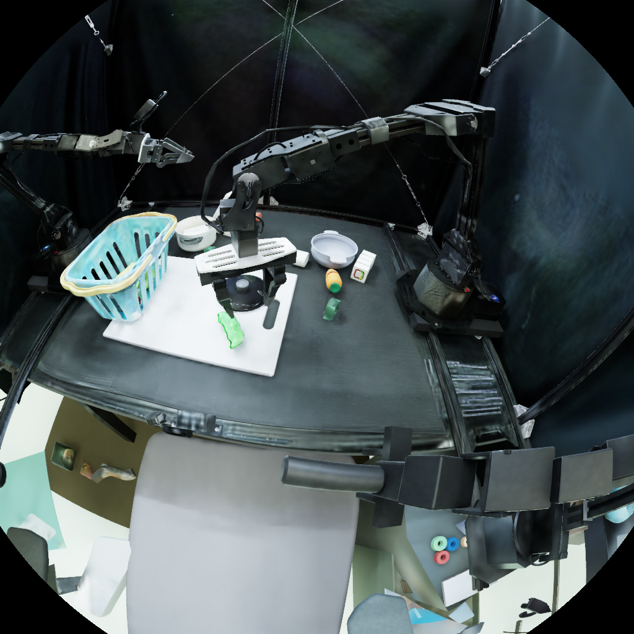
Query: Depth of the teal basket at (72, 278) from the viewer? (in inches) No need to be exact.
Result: 12 in
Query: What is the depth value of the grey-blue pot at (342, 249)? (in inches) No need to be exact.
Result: 27 in
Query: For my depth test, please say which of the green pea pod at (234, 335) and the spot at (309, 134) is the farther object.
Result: the green pea pod at (234, 335)
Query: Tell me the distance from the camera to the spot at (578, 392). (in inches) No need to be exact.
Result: 11 in
